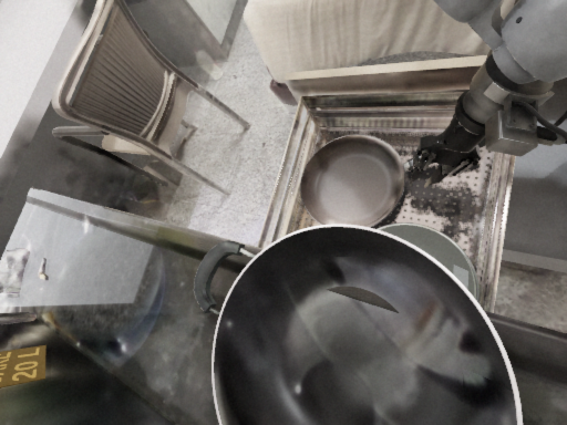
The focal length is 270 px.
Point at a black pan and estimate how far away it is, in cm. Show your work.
Location: (461, 361)
Endpoints: (217, 324), (491, 324)
Size in the image = 491 − 217 = 274 px
Actual size ≈ 21.8 cm
Depth = focal length × actual size / size in the image = 270 × 21.8 / 274 = 21.5 cm
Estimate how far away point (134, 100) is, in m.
0.922
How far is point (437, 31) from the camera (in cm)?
60.4
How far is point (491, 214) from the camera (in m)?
0.475
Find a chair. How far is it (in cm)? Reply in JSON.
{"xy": [120, 99], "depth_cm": 87.8}
